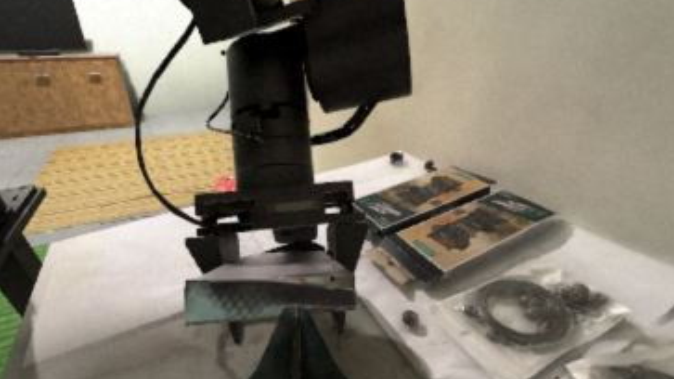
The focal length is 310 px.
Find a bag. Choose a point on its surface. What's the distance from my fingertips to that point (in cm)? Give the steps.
Where the fingertips would meet: at (292, 325), depth ≈ 9.7 cm
Bag: at (531, 324), depth ≈ 24.9 cm
Ahead = object depth - fingertip depth = 24.9 - 9.7 = 15.2 cm
Right of the fingertips ≈ 19.1 cm
Down from the fingertips ≈ 5.5 cm
Straight-line distance = √(ahead² + right² + down²) = √(15.2² + 19.1² + 5.5²) = 25.0 cm
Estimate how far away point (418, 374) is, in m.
0.233
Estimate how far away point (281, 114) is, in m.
0.203
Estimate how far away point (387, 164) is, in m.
0.543
